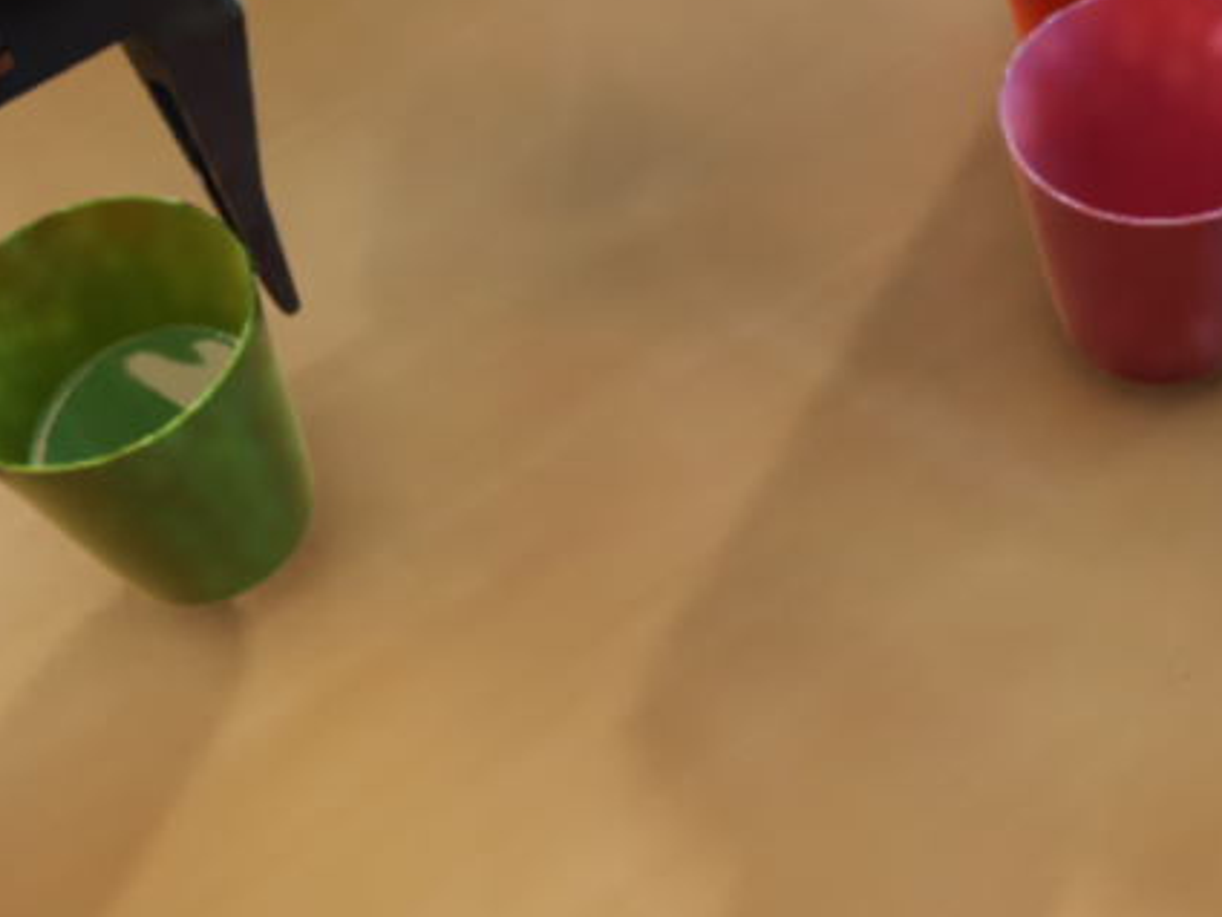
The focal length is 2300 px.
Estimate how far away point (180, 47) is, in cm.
47.9
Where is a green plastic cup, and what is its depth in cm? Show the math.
Position in the image: (125, 413)
Edges: (43, 518), (250, 262)
Size in pixels = √((250 − 43)² + (518 − 262)²) = 329 px
Actual size ≈ 7.3 cm
Distance = focal length × actual size ÷ size in pixels = 2300 × 7.3 ÷ 329 = 51.0 cm
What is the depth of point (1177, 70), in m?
0.584
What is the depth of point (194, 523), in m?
0.529
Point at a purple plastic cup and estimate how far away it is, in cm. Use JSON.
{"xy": [1108, 93], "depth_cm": 58.8}
